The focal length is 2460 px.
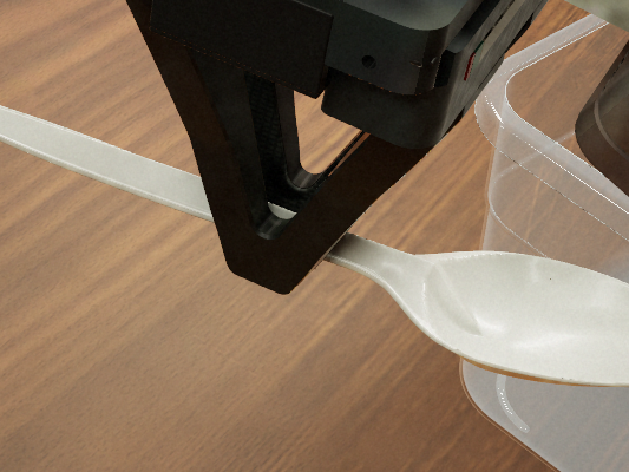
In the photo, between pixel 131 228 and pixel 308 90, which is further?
pixel 131 228

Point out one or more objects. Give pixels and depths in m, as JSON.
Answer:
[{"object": "white spoon", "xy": [523, 335], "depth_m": 0.479}]

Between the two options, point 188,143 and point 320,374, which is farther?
point 188,143

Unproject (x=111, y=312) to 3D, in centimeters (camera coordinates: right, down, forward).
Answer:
(-5.6, 2.1, 67.6)

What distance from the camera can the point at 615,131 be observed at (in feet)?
1.311

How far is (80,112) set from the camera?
0.742 m

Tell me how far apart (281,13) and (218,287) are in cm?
30.6

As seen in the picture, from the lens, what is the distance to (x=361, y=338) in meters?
0.683

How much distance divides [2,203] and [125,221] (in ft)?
0.117

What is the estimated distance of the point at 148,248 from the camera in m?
0.698

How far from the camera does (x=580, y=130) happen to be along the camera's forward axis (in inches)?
15.97

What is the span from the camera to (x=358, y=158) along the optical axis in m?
0.442

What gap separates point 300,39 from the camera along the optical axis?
390 millimetres

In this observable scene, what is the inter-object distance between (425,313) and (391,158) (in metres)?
0.042

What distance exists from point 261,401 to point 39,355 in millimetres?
61

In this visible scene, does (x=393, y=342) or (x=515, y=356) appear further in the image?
(x=393, y=342)

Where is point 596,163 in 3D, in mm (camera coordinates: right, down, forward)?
(46, -12, 404)

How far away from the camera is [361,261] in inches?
18.78
